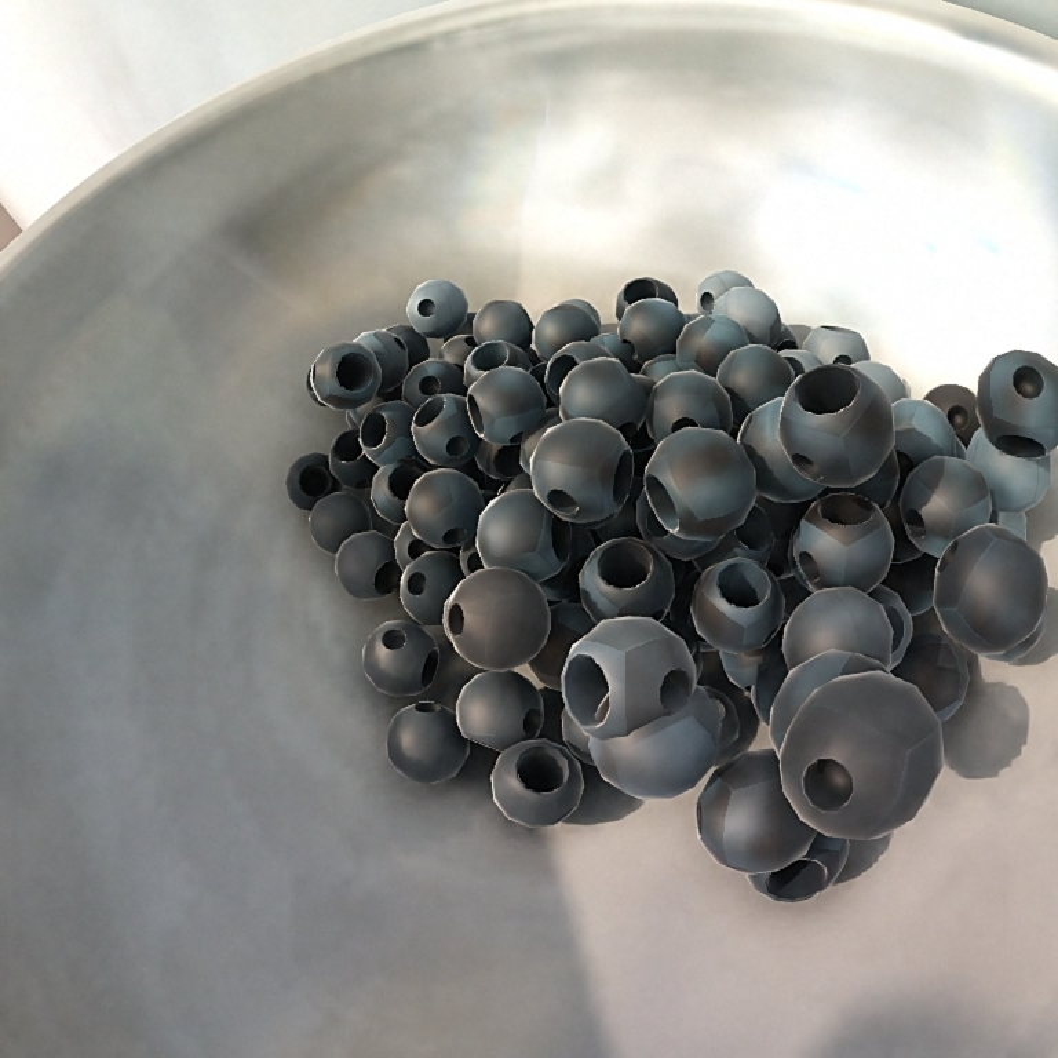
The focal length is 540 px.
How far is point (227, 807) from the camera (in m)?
0.10
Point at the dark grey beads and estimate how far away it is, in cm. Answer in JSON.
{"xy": [591, 510], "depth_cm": 8.5}
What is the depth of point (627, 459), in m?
0.09
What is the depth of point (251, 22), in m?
0.20
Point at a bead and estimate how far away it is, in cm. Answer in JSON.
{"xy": [478, 619], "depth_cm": 8.2}
